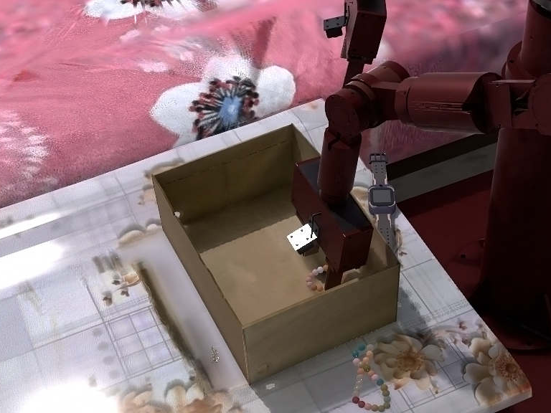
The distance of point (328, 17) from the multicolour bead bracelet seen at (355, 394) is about 0.79 m.
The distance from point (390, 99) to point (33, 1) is 1.03 m.
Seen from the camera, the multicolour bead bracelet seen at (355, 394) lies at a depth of 1.32 m.
